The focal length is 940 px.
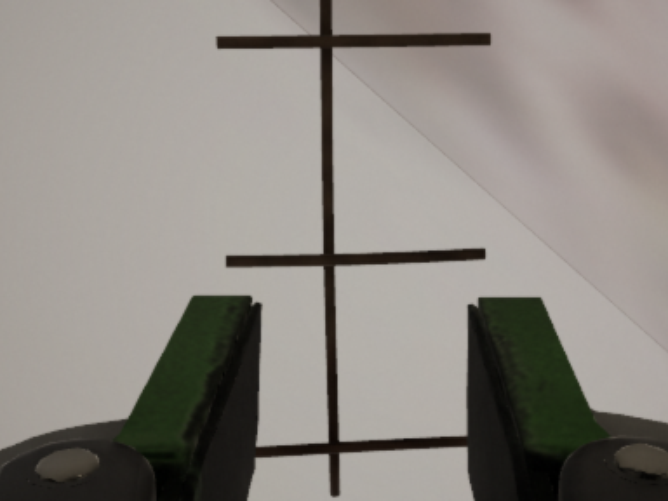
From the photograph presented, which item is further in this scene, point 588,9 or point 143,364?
point 143,364

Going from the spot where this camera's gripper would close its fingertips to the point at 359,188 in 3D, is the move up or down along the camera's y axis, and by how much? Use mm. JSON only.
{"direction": "up", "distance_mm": 33}

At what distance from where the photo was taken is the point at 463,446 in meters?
0.268

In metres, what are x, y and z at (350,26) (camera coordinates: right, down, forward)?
(0.004, -0.057, 0.239)

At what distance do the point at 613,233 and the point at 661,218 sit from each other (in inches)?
0.54

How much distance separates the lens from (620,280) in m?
0.258

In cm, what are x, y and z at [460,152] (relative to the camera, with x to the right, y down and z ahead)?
(3.4, -2.6, 24.8)

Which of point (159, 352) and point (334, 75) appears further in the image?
point (159, 352)

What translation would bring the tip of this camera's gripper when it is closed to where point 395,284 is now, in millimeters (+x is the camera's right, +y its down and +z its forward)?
(13, -7, 146)

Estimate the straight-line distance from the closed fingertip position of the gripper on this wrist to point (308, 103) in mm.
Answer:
144

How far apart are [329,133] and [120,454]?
18.0cm

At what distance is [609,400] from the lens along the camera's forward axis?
0.269 meters

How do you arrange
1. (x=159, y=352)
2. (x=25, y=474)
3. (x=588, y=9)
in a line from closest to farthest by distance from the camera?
(x=25, y=474)
(x=588, y=9)
(x=159, y=352)

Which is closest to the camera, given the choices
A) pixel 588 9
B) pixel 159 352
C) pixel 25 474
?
pixel 25 474

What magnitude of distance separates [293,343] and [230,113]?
0.066 metres

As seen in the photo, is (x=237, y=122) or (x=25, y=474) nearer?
(x=25, y=474)

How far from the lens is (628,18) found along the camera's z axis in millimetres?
237

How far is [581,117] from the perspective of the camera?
24.5 cm

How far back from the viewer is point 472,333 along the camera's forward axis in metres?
0.103

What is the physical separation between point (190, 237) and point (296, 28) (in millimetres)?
63

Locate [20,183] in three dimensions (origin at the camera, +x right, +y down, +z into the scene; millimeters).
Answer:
(-83, -18, 253)

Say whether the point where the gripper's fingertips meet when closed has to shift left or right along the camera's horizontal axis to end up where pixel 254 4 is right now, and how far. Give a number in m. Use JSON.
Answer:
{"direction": "left", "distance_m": 0.024}

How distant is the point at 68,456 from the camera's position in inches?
2.69

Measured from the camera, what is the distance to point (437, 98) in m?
0.244

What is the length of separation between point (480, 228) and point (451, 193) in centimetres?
1.3

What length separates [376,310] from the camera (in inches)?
10.30

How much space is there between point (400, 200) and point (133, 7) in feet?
0.278
